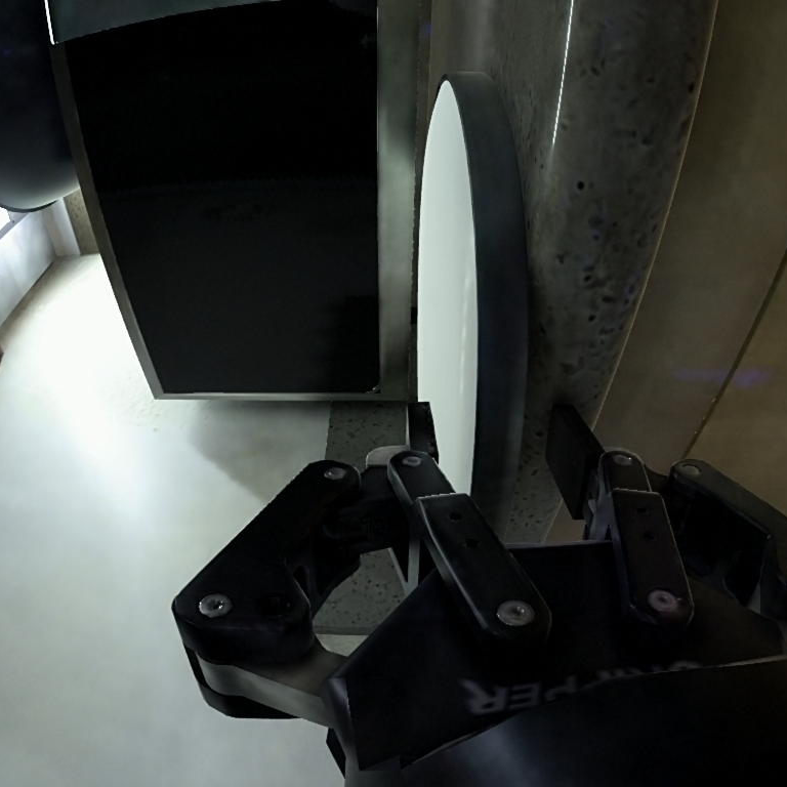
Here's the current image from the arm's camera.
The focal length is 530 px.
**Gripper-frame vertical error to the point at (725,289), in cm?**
Up by 4.7 cm.

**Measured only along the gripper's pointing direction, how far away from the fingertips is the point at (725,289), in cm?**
2.2 cm.

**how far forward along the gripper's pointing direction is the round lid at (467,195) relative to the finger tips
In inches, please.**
0.5 in.

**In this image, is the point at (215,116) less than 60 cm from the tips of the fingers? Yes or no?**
Yes.

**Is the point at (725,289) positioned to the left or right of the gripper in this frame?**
Right.

